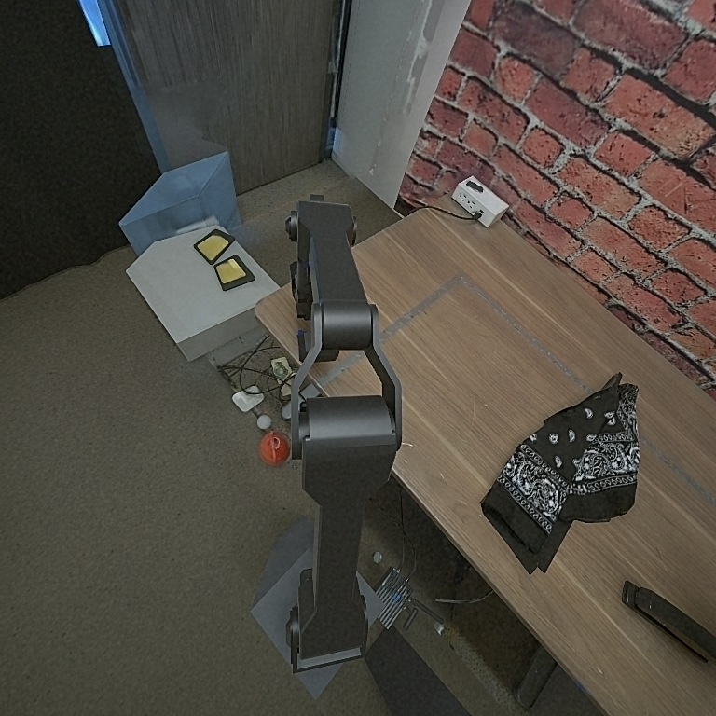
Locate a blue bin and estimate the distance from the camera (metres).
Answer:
[212,178], 1.512 metres

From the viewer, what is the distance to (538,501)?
0.58m

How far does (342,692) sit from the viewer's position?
108.0 cm

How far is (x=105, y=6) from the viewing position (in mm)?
1005

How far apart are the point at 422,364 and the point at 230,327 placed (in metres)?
1.05

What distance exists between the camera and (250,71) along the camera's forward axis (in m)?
1.46

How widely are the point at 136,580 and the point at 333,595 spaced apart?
1.20 metres

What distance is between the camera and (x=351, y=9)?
1.56 metres

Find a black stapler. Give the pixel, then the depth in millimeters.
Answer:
(643, 598), 525 millimeters

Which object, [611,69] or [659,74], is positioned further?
[611,69]

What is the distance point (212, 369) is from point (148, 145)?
3.330ft

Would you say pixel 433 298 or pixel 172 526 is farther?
pixel 172 526

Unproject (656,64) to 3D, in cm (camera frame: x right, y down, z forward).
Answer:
(52.5, -51.5, 55.7)

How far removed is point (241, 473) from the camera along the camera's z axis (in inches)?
50.93

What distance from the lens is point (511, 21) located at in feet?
2.17

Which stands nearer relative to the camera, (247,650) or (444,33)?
(247,650)

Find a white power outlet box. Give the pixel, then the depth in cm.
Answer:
(482,201), 85.6 cm

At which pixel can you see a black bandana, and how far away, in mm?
(529, 502), 574 mm

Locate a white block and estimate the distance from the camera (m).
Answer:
(175, 272), 1.398 m

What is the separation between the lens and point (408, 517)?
4.427 ft

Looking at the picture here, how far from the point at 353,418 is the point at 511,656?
1.60m

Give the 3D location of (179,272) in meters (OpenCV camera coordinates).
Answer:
(-0.790, -0.377, 1.402)
